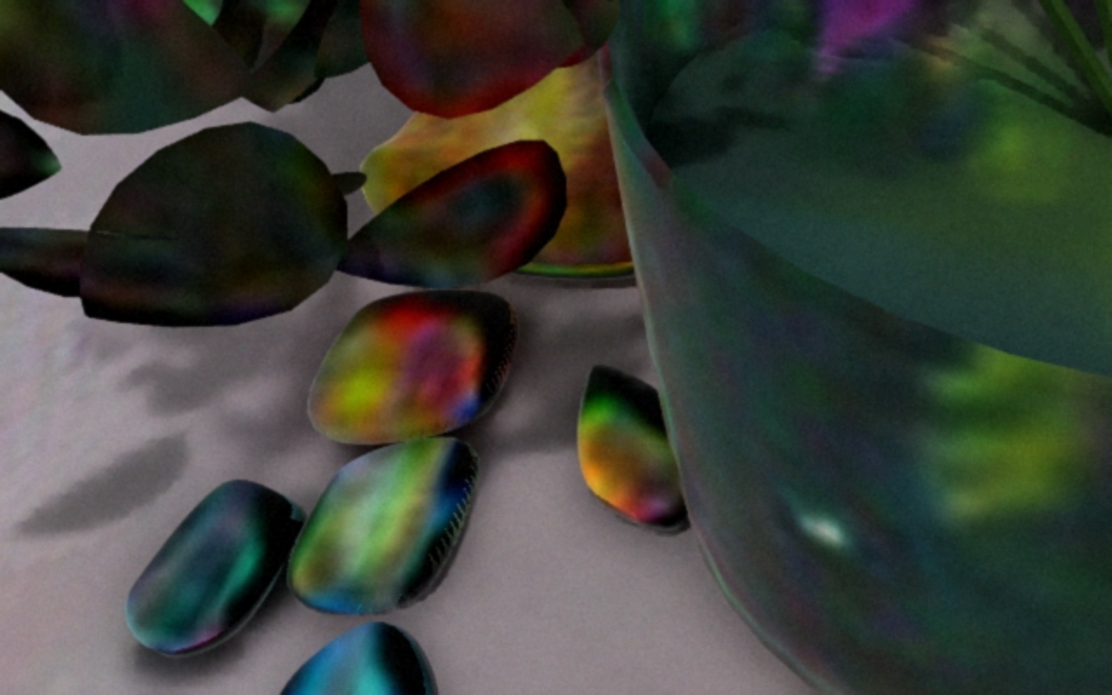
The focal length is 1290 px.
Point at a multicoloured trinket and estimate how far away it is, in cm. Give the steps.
Pixel: (431, 353)
Opposite edges: (316, 376), (514, 354)
Size in pixels = √((514 - 316)² + (376 - 354)²) = 199 px
Physical size ≈ 4.5 cm
Distance from the camera = focal length · physical size / size in pixels = 1290 · 4.5 / 199 = 29.2 cm
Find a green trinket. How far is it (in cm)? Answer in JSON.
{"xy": [369, 549], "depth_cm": 25.2}
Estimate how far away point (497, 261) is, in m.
0.20
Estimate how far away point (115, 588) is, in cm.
26.3
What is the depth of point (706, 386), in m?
0.20
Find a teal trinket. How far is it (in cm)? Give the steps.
Pixel: (209, 596)
Opposite edges: (154, 651), (275, 490)
Size in pixels = √((275 - 154)² + (651 - 490)²) = 201 px
Physical size ≈ 4.2 cm
Distance from the camera = focal length · physical size / size in pixels = 1290 · 4.2 / 201 = 27.0 cm
